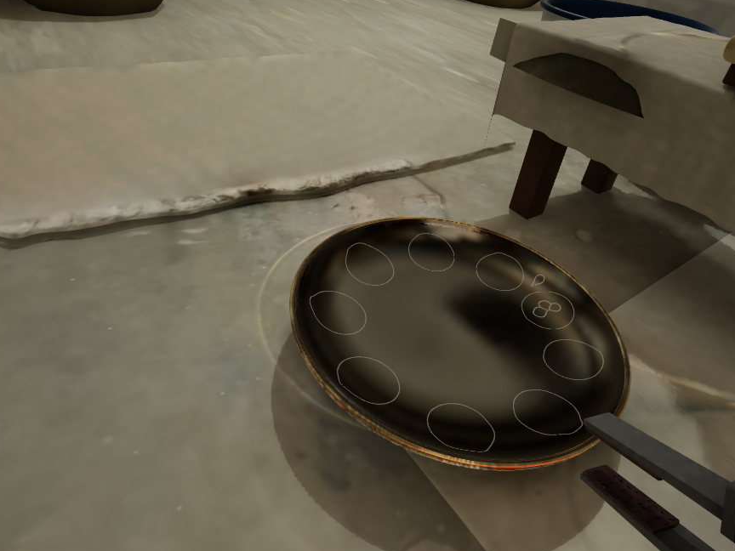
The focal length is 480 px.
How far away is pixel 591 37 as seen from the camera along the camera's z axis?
0.56 metres

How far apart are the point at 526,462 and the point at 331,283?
9.76 inches

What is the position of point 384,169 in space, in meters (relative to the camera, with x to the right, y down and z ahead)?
(0.028, -0.173, 0.779)

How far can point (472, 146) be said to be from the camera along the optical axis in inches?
34.90

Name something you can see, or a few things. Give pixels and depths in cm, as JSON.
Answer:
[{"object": "beige cloth", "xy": [122, 128], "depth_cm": 80.4}]

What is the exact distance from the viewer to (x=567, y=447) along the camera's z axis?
36.2 cm

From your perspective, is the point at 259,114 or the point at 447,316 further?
the point at 259,114

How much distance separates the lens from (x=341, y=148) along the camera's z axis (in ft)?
2.72

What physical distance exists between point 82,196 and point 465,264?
499 mm

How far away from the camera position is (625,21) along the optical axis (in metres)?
0.67

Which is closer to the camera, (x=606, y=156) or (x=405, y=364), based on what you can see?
(x=405, y=364)

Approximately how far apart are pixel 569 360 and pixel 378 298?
0.650 ft

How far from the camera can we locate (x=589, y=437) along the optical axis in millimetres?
370

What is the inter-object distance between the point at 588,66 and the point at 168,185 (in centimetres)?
56.4

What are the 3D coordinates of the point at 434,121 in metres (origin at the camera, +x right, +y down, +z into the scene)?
(0.138, -0.317, 0.972)

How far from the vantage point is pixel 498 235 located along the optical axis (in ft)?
1.90

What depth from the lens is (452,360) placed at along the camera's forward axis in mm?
451

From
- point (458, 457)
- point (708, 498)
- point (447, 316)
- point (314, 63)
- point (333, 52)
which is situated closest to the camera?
point (708, 498)
